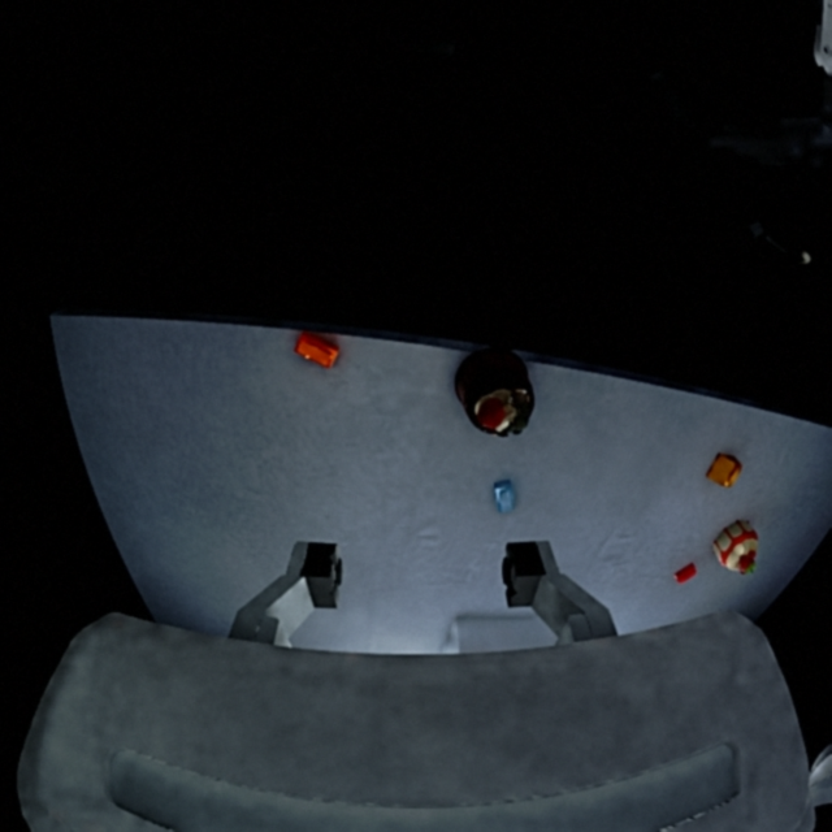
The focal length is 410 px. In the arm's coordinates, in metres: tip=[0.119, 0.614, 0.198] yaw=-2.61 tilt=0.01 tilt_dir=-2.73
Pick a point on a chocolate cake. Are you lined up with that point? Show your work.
Chocolate cake: pixel (497, 378)
Going straight down, the gripper lands at: (417, 351)
Gap right in the picture ≈ 0.055 m
Gap up in the picture ≈ -0.003 m
Picture right, in the arm's axes = (cos(yaw), sin(yaw)) = (cos(-2.61), sin(-2.61)) = (-0.862, -0.507)
Picture up, in the arm's axes = (-sin(yaw), cos(yaw)) = (0.507, -0.862)
Move = gap right · picture right + gap up · picture up = 0.055 · (-0.862, -0.507) + (-0.003) · (0.507, -0.862) = (-0.049, -0.025) m
Goal = tip + move = (0.119, 0.614) + (-0.049, -0.025) = (0.070, 0.589) m
Length of the move = √((-0.049)² + (-0.025)²) = 0.055 m
Lined up (within 0.02 m)? 0.055 ≥ 0.02, so no
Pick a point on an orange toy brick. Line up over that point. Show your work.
Orange toy brick: pixel (724, 471)
Going straight down, the gripper lands at: (417, 351)
Gap right in the picture ≈ 0.345 m
Gap up in the picture ≈ -0.122 m
Picture right, in the arm's axes = (cos(yaw), sin(yaw)) = (cos(-2.61), sin(-2.61)) = (-0.862, -0.507)
Picture up, in the arm's axes = (-sin(yaw), cos(yaw)) = (0.507, -0.862)
Move = gap right · picture right + gap up · picture up = 0.345 · (-0.862, -0.507) + (-0.122) · (0.507, -0.862) = (-0.359, -0.070) m
Goal = tip + move = (0.119, 0.614) + (-0.359, -0.070) = (-0.240, 0.544) m
Length of the move = √((-0.359)² + (-0.070)²) = 0.366 m
Lined up before moving (within 0.02 m)? 0.366 ≥ 0.02, so no
